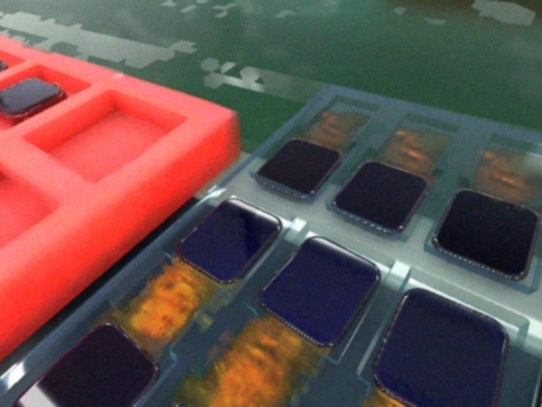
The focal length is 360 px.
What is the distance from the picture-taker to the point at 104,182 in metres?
0.148

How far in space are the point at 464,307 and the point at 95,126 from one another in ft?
0.664

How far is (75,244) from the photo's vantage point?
13.1 centimetres

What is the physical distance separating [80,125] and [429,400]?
8.12 inches

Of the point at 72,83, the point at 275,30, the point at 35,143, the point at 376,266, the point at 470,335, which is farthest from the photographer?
the point at 275,30

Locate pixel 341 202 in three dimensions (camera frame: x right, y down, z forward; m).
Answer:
(0.031, 0.000, 0.161)

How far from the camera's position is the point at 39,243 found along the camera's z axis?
0.126m

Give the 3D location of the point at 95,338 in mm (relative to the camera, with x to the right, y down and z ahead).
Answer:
(-61, 47, 123)

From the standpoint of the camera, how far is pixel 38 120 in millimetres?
188

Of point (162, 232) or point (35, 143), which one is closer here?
point (162, 232)

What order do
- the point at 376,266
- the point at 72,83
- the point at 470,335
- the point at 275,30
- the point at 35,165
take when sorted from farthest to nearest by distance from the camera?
the point at 275,30
the point at 72,83
the point at 35,165
the point at 376,266
the point at 470,335

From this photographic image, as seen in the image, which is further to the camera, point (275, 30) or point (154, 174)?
point (275, 30)

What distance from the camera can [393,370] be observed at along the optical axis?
111mm

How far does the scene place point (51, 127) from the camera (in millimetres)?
188

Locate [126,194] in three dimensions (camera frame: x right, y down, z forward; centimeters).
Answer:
(-5.8, -0.3, 14.2)

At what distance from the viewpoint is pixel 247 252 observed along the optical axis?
0.476 feet

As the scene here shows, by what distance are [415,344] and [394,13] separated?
1.045 feet

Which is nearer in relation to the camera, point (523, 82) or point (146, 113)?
point (146, 113)

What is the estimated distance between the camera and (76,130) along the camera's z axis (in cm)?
20.0

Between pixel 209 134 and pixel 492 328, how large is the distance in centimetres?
13.2

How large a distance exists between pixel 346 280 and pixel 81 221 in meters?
0.100

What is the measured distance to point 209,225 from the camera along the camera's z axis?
15.7cm
